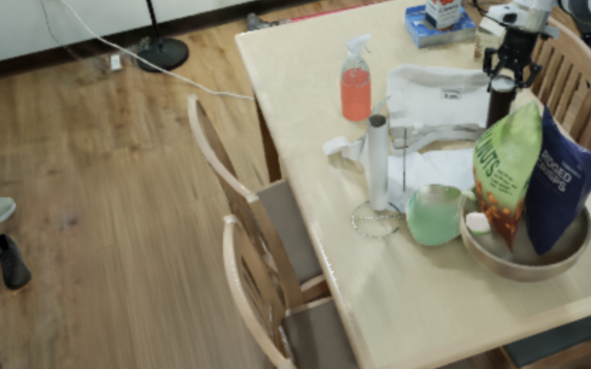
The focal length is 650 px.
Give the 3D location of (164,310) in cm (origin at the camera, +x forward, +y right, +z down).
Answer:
(236.2, -46.3, 44.4)

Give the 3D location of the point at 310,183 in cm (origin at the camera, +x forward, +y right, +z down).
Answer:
(167.6, 3.9, -0.2)

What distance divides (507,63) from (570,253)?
18.18 inches

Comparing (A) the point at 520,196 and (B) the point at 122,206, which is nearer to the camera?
(A) the point at 520,196

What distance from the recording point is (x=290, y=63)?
203.8 centimetres

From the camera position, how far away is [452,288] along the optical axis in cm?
141.9

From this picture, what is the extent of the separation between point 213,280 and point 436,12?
4.059 feet

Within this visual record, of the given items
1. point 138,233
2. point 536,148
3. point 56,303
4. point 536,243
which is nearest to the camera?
point 536,148

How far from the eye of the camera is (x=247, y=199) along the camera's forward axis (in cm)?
152.0

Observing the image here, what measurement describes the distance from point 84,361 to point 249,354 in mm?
555

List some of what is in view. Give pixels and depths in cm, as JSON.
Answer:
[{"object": "green pouch bag", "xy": [503, 141], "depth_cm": 137.1}, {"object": "spray bottle", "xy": [358, 104], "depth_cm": 177.0}, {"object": "blue box", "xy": [463, 27], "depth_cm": 200.9}]

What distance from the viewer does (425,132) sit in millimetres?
1762

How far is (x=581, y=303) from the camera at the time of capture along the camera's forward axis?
4.466ft

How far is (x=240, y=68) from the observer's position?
3298 mm

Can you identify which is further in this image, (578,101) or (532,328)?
(578,101)

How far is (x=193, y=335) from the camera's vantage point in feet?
7.476

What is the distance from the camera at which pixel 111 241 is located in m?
2.603

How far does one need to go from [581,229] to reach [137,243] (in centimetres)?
173.0
